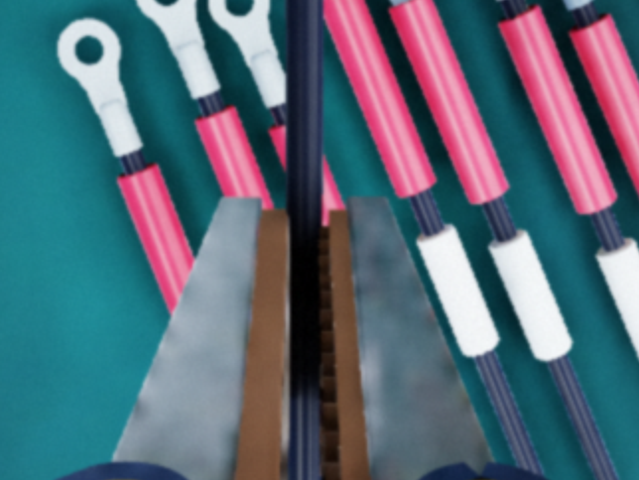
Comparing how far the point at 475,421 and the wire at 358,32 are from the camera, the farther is the wire at 358,32.
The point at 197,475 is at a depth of 7.5 cm.
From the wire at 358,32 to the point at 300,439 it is 9.3 cm.
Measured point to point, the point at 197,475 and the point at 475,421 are 2.1 cm apart.
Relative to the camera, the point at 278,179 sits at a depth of 20.7 cm.
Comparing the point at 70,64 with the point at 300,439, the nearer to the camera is the point at 300,439.
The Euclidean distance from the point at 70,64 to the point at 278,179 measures 4.3 cm.
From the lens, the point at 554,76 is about 20.0 cm away.
